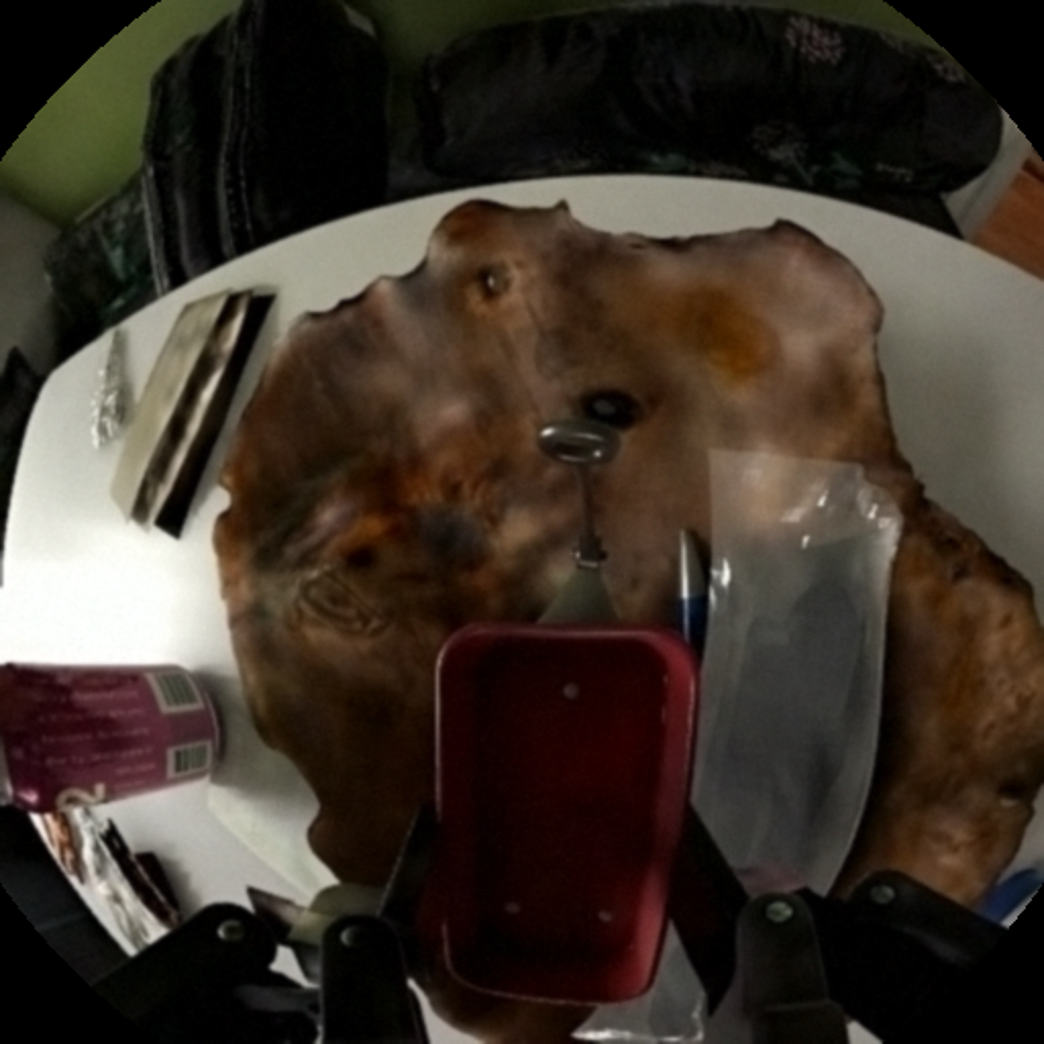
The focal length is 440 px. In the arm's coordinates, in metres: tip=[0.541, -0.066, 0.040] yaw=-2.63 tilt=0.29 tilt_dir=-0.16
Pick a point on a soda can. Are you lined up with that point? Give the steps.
Soda can: at (127, 726)
Going straight down, the gripper lands at: (573, 770)
Error right in the image ~ -0.176 m
Error up in the image ~ -0.009 m (as if seen from straight overhead; perspective puts the point's pixel above the landing spot)
Image right, in the arm's axes = (cos(yaw), sin(yaw)) = (cos(-2.63), sin(-2.63)) = (-0.872, -0.490)
Image up, in the arm's axes = (-sin(yaw), cos(yaw)) = (0.490, -0.872)
Move = error right * image right + error up * image up = -0.176 * (-0.872, -0.490) + (-0.009) * (0.490, -0.872) = (0.149, 0.094) m
Goal = tip + move = (0.541, -0.066) + (0.149, 0.094) = (0.690, 0.028) m
Distance to move = sqrt(0.149**2 + 0.094**2) = 0.176 m
Lined up (within 0.02 m)? 0.176 >= 0.02, so no
